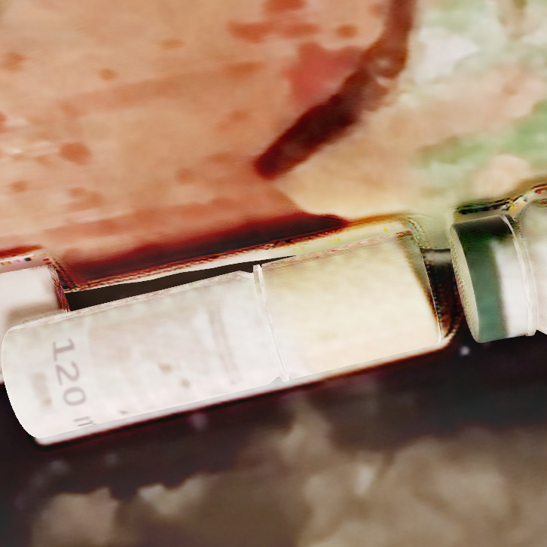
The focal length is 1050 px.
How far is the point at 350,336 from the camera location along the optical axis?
0.367m

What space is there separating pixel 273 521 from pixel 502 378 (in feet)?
0.324

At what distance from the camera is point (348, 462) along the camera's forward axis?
37.8 cm

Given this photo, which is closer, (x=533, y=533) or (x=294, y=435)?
(x=533, y=533)

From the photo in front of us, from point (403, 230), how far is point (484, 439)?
0.265 feet

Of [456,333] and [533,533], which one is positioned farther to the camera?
[456,333]

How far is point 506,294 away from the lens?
1.160 ft

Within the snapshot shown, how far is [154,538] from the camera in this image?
37.6 cm

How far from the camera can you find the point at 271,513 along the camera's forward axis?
37.4 cm

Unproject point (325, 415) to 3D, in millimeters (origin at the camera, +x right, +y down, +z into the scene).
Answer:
(19, 53, 389)

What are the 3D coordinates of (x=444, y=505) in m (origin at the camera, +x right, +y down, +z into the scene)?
(0.060, 0.081, 0.365)

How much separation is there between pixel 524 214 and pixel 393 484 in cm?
10.6

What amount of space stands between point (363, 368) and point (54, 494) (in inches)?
4.92

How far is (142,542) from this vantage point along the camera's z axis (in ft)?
1.234

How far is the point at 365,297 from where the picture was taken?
14.32 inches

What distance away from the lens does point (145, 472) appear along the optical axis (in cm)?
39.0
